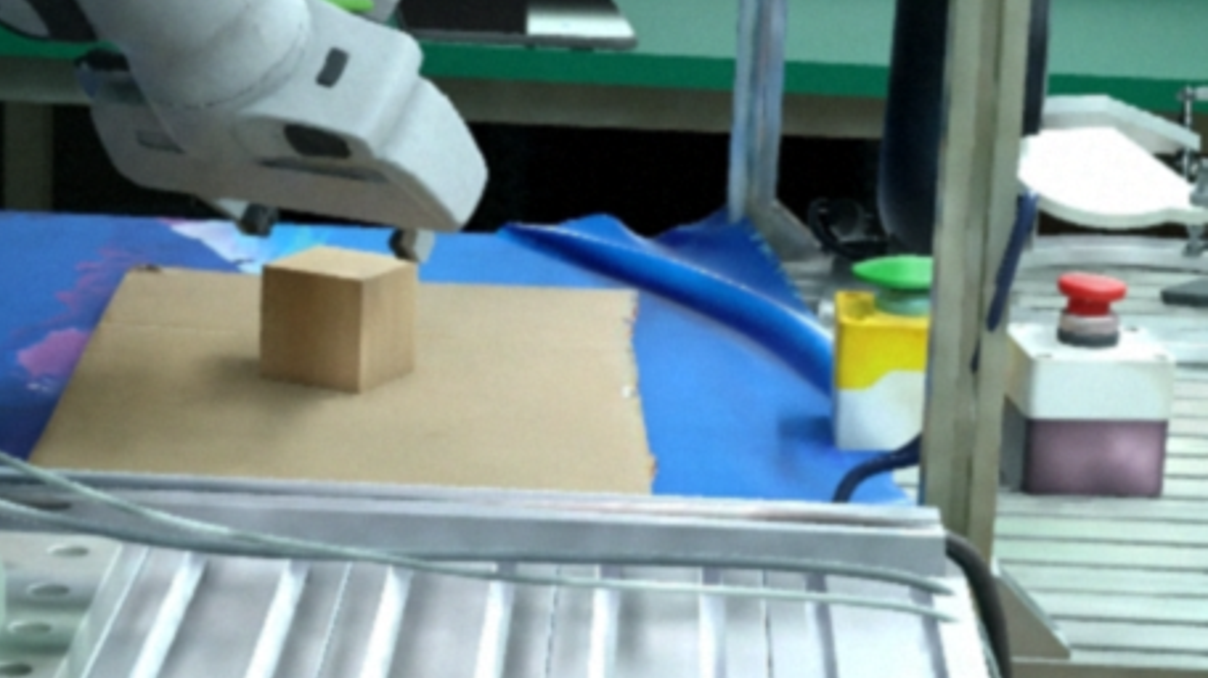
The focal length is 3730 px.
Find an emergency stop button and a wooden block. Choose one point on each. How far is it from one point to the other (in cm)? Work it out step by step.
Emergency stop button: pixel (1060, 387), depth ≈ 177.5 cm
Wooden block: pixel (351, 295), depth ≈ 187.7 cm
Gap across the image ≈ 34.5 cm
Depth gap = 187.7 − 177.5 = 10.2 cm
Total distance = √(gap across the image² + depth gap²) = √(34.5² + 10.2²) = 36.0 cm
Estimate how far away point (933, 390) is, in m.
1.521
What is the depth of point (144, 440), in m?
1.782
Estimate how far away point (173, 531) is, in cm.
148.9
